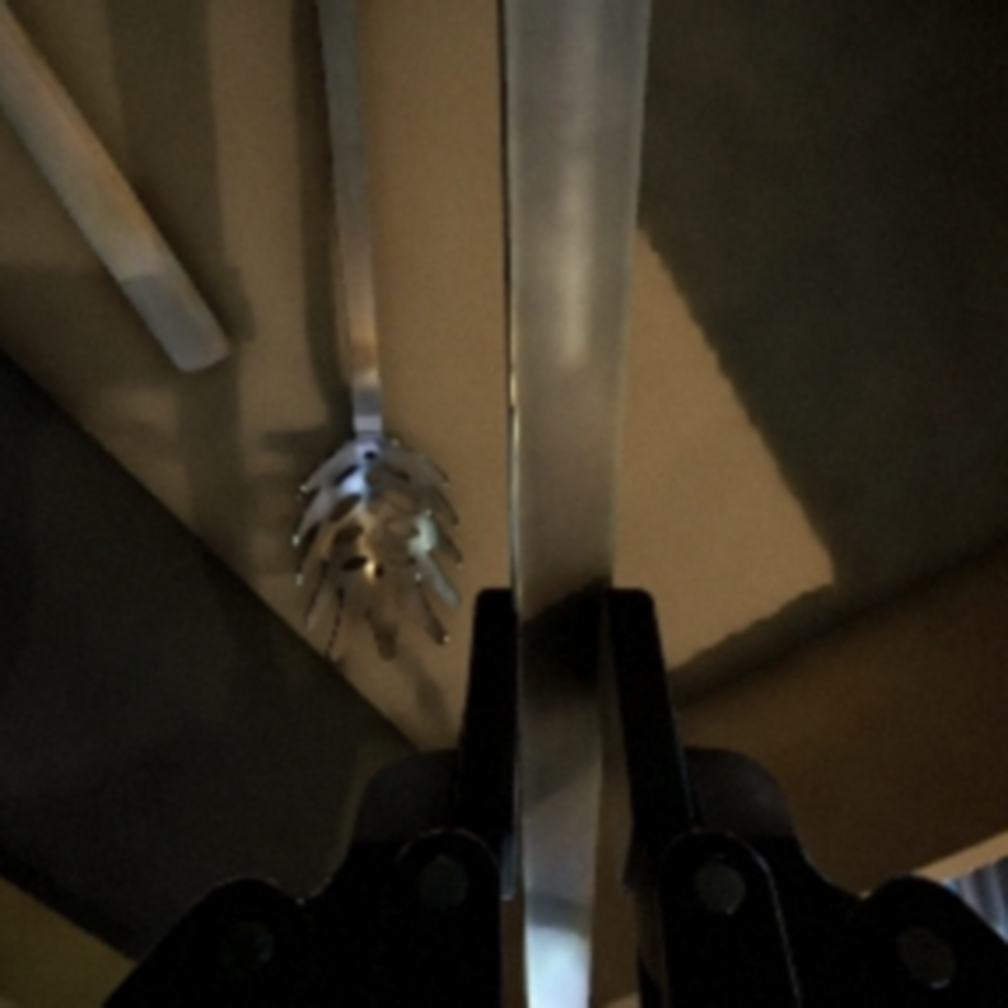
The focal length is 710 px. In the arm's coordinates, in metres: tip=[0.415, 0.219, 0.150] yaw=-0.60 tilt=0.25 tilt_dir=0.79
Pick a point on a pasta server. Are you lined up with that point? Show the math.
Pasta server: pixel (369, 400)
Where the gripper would land: (519, 360)
Offset right in the picture ≈ -0.050 m
Offset up in the picture ≈ -0.005 m
Picture right, in the arm's axes = (cos(yaw), sin(yaw)) = (cos(-0.60), sin(-0.60)) = (0.825, -0.565)
Picture up, in the arm's axes = (-sin(yaw), cos(yaw)) = (0.565, 0.825)
Move = offset right × picture right + offset up × picture up = -0.050 × (0.825, -0.565) + (-0.005) × (0.565, 0.825) = (-0.044, 0.024) m
Target = tip + move = (0.415, 0.219) + (-0.044, 0.024) = (0.371, 0.243) m
Distance to move = √((-0.044)² + 0.024²) = 0.050 m
Lined up (within 0.02 m)? 0.050 ≥ 0.02, so no
